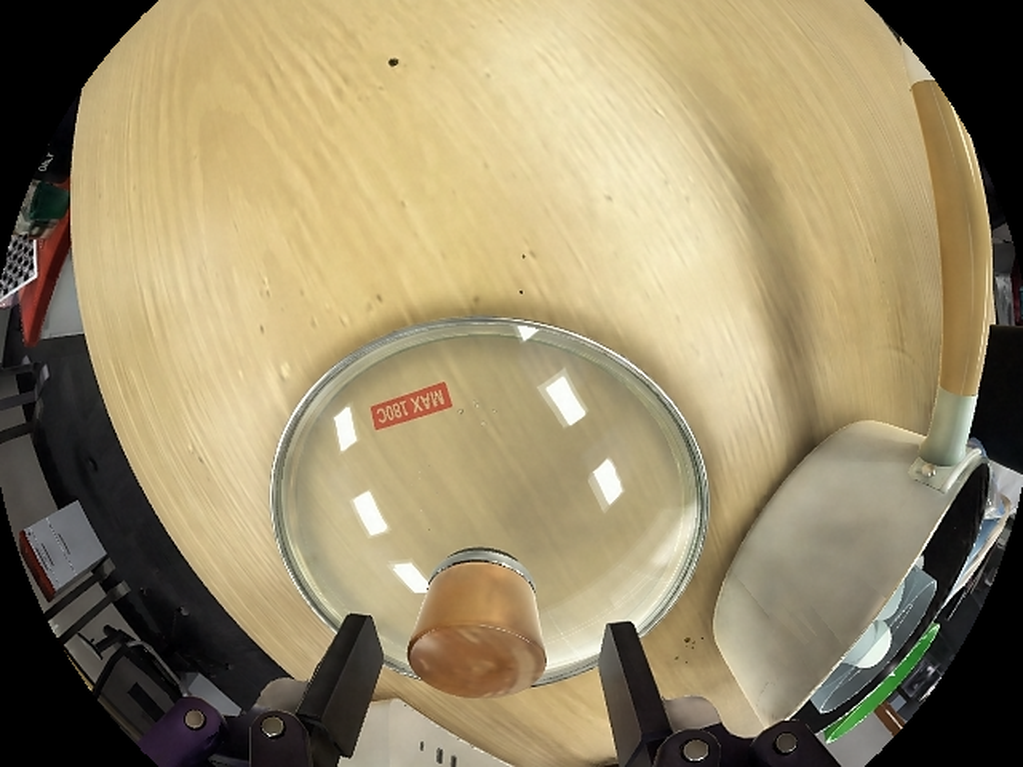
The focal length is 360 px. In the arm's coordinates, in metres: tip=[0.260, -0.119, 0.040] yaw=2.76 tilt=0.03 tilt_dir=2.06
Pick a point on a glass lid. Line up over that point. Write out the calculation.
Glass lid: at (403, 486)
Spot straight below the gripper: (491, 598)
Offset right in the picture ~ -0.025 m
Offset up in the picture ~ 0.038 m
Picture right, in the arm's axes = (cos(yaw), sin(yaw)) = (cos(2.76), sin(2.76)) = (-0.928, 0.372)
Picture up, in the arm's axes = (-sin(yaw), cos(yaw)) = (-0.372, -0.928)
Move = offset right * picture right + offset up * picture up = -0.025 * (-0.928, 0.372) + 0.038 * (-0.372, -0.928) = (0.009, -0.045) m
Goal = tip + move = (0.260, -0.119) + (0.009, -0.045) = (0.269, -0.164) m
Length of the move = sqrt(0.009**2 + (-0.045)**2) = 0.046 m
Lined up before moving (within 0.02 m)? 0.046 >= 0.02, so no
